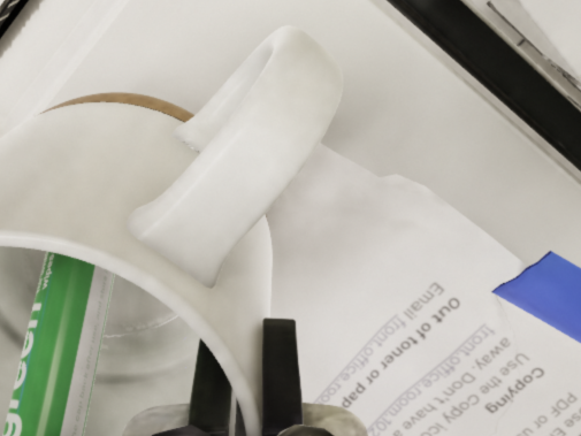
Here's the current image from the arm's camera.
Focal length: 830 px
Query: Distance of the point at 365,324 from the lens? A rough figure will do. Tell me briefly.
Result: About 0.31 metres.
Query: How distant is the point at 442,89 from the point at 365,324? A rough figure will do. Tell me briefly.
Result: roughly 0.09 metres
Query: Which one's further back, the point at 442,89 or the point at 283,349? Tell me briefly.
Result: The point at 442,89.
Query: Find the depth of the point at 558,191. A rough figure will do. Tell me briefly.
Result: 0.29 metres.
